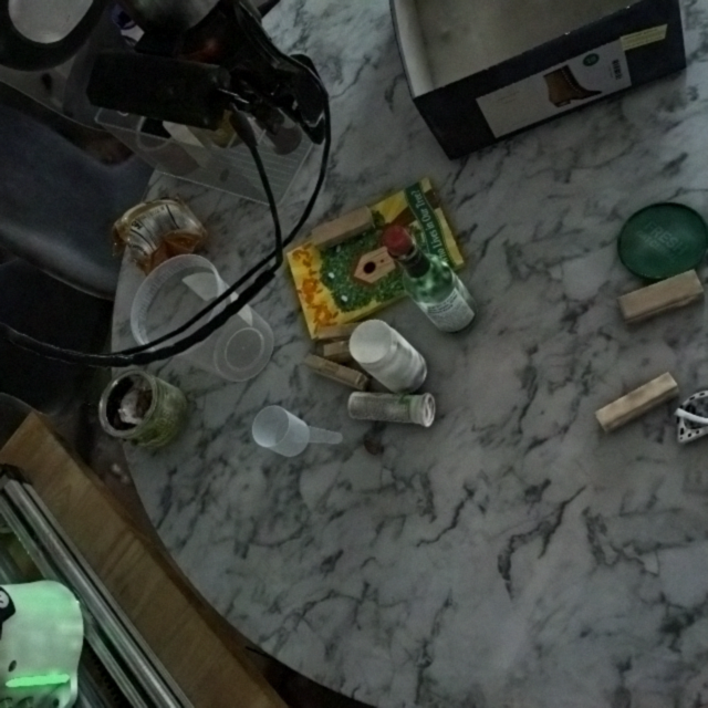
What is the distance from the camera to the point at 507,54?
935 mm

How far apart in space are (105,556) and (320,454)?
0.327 metres

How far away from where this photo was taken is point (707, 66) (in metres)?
0.819

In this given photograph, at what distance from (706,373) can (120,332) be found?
0.725m

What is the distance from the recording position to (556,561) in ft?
2.328

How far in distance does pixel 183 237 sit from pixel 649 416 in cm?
60.9

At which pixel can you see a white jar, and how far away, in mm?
[406,361], 784 mm

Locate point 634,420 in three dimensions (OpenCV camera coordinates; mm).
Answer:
(260, 62, 724)

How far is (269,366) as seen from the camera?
0.927 meters

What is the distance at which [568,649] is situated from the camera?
68.0cm

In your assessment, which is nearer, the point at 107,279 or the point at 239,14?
the point at 239,14

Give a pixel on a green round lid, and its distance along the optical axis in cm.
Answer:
[672, 235], 76.6 cm

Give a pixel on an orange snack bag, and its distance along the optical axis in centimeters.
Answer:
(168, 228), 101.6 centimeters

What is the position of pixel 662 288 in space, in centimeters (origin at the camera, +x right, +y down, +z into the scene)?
(29.2, -6.2, 74.0)

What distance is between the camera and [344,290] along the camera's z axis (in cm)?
90.8

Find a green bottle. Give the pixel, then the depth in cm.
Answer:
(458, 304), 78.4 cm

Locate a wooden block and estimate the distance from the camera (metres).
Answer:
(668, 300), 0.733 metres

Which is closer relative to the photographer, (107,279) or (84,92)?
(107,279)

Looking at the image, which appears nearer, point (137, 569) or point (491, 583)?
point (491, 583)

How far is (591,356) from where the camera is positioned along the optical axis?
763 millimetres

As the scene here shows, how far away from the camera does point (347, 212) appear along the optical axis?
0.958m

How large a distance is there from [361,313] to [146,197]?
0.431 metres
